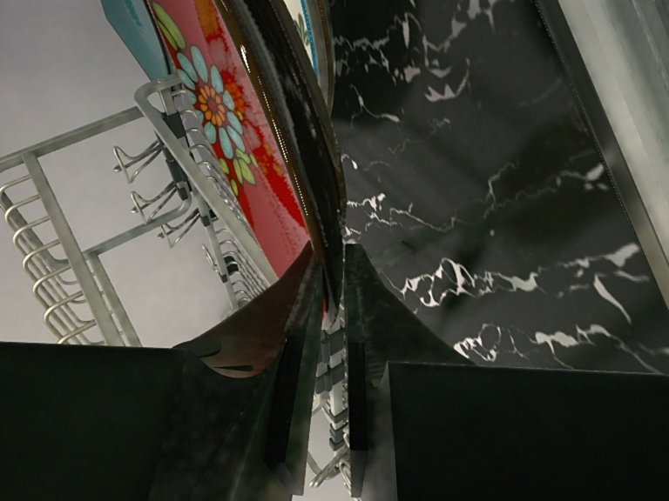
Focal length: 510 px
Ranking the silver metal dish rack @ (177, 147) and the plate @ (327, 13) by distance from the camera, which comes out farther? Reply in plain English.
The silver metal dish rack, it's more distant.
closest to cam between the spot at (484, 376) and the spot at (16, 138)? Reply in plain English.
The spot at (484, 376) is closer to the camera.
Where along the depth axis is the spot at (503, 265), counting from the camera? Measure in millimeters. Reply in plain English.
Somewhere near 277 millimetres.
